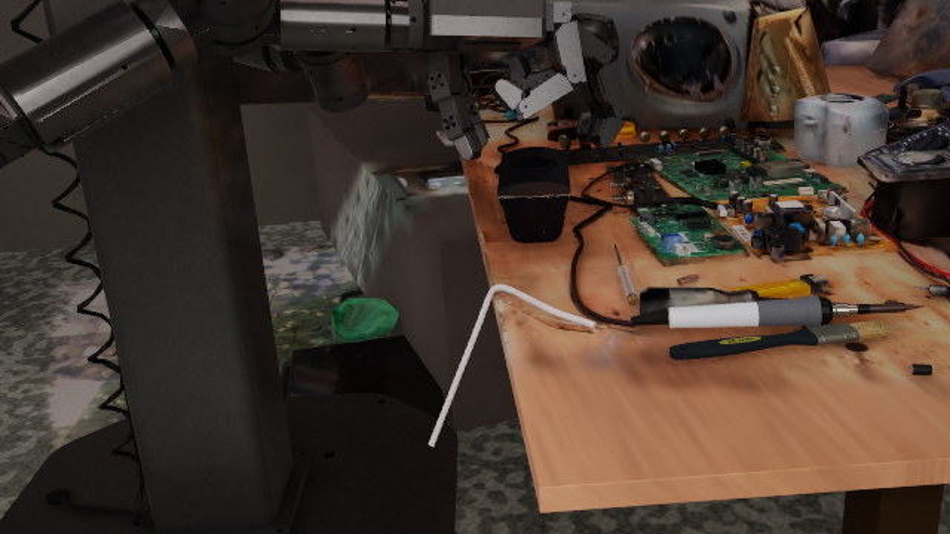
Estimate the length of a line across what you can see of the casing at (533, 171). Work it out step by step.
Physical size ~ 6.8 cm
Endpoints: (500, 172), (568, 170)
Size in the image = sqrt((568 - 500)**2 + (172 - 170)**2) = 68 px
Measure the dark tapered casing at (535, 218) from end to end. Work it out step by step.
Physical size ~ 5.7 cm
Endpoints: (506, 220), (565, 218)
Size in the image = sqrt((565 - 506)**2 + (220 - 218)**2) = 59 px
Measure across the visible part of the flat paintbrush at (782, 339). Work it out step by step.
Physical size ~ 17.4 cm
Endpoints: (669, 354), (891, 326)
Size in the image = sqrt((891 - 669)**2 + (354 - 326)**2) = 224 px
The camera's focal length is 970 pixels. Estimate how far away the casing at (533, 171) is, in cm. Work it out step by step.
Distance = focal length * physical size / size in the image = 970 * 6.8 / 68 = 97.0 cm
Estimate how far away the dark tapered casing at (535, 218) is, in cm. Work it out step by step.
Distance = focal length * physical size / size in the image = 970 * 5.7 / 59 = 93.7 cm
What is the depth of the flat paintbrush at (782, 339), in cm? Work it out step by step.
Distance = focal length * physical size / size in the image = 970 * 17.4 / 224 = 75.3 cm
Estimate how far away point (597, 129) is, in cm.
89.9
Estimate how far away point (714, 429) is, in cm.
62.3
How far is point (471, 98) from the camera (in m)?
1.010
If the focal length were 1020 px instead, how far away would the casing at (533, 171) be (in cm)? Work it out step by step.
Distance = focal length * physical size / size in the image = 1020 * 6.8 / 68 = 102.0 cm
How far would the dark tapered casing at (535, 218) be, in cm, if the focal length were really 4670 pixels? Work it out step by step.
Distance = focal length * physical size / size in the image = 4670 * 5.7 / 59 = 451.2 cm
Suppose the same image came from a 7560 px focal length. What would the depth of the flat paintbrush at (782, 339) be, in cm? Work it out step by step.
Distance = focal length * physical size / size in the image = 7560 * 17.4 / 224 = 587.2 cm
